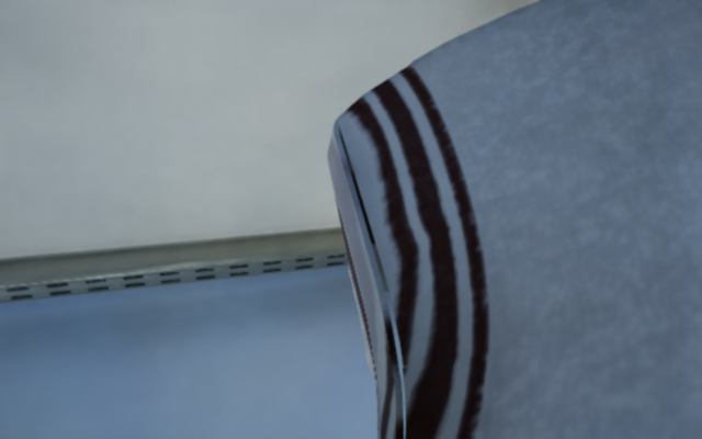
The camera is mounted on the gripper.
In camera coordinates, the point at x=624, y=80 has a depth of 12.9 centimetres.
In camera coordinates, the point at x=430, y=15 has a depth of 45.3 centimetres.
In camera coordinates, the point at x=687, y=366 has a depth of 9.6 centimetres.
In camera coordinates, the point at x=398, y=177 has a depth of 13.7 centimetres.
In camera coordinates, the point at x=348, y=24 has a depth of 44.2 centimetres.
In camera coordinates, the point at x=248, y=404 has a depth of 49.5 centimetres.
